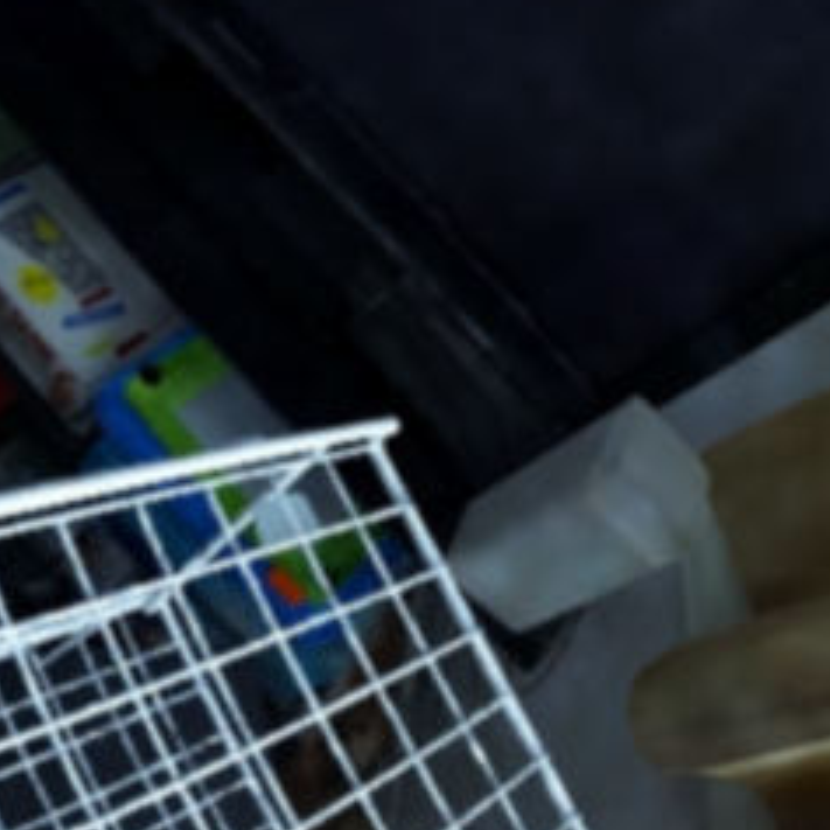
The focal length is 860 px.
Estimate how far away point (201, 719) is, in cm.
62.2
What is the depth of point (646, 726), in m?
0.525
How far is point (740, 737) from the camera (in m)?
0.473
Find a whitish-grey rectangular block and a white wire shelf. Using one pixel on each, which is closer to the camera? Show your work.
Whitish-grey rectangular block: pixel (534, 562), depth ≈ 69.0 cm
White wire shelf: pixel (285, 520), depth ≈ 28.1 cm
Depths: 28.1 < 69.0
Closer to the camera: white wire shelf
